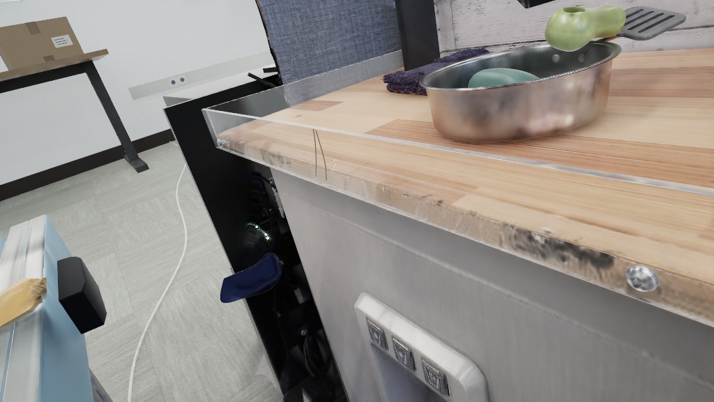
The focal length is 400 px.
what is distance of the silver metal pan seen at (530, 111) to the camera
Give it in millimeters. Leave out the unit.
182
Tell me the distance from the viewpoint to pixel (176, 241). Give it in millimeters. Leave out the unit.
1459
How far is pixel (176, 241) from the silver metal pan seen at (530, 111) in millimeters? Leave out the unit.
1485
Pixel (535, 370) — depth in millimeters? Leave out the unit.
186
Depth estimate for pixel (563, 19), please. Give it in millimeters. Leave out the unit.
204
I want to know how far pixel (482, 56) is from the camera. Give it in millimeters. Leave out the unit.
258
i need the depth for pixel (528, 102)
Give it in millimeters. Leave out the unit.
180
